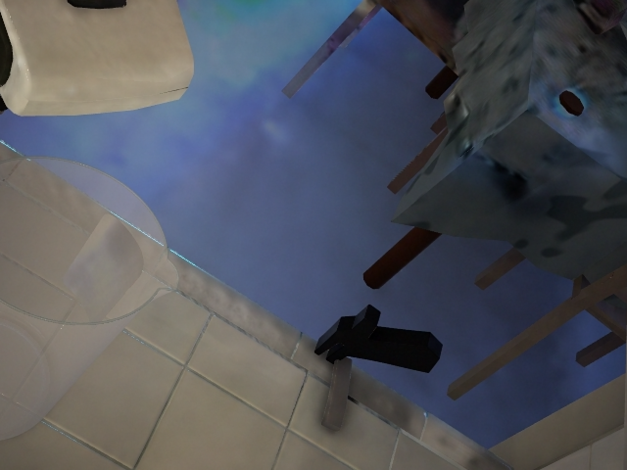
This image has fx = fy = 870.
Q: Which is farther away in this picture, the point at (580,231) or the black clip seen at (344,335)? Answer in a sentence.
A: Of the point at (580,231) and the black clip seen at (344,335), the camera is farther from the point at (580,231).
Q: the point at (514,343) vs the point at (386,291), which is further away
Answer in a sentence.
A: When the point at (514,343) and the point at (386,291) are compared by camera distance, the farther is the point at (386,291).
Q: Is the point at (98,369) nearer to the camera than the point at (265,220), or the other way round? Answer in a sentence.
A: When the point at (265,220) and the point at (98,369) are compared by distance to the camera, the closer is the point at (98,369).
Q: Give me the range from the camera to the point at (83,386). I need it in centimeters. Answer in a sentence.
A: The point at (83,386) lies at roughly 72 cm from the camera.
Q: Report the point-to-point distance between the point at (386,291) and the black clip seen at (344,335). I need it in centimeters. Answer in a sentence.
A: Between the point at (386,291) and the black clip seen at (344,335), the distance is 151 cm.
